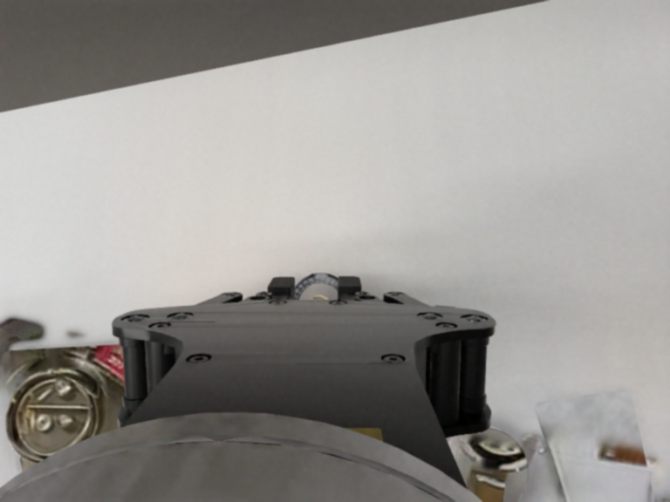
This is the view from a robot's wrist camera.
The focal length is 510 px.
| distance from camera to the spot at pixel (144, 463) | 1.2 inches |
| distance from camera to the spot at pixel (212, 417) | 1.4 inches |
| distance from camera to the spot at pixel (98, 358) | 7.7 inches |
| distance from camera to the spot at pixel (278, 387) | 3.2 inches |
| distance from camera to the spot at pixel (211, 394) | 3.1 inches |
| distance from camera to the spot at pixel (242, 315) | 4.8 inches |
| the spot at pixel (361, 295) distance from viewpoint | 6.3 inches |
